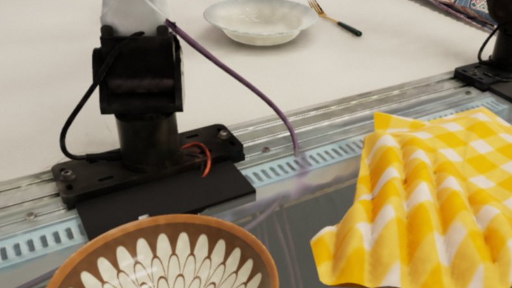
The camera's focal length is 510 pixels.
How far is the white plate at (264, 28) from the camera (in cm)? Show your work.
True span ≈ 19.8 cm
Opposite edges: (206, 21), (317, 21)
Span in pixels = 317 - 206 = 111 px
Depth = focal length × true span / span in pixels = 510 × 19.8 / 111 = 91.0 cm
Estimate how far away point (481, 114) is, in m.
0.65
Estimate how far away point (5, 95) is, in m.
0.70
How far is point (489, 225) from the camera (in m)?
0.46
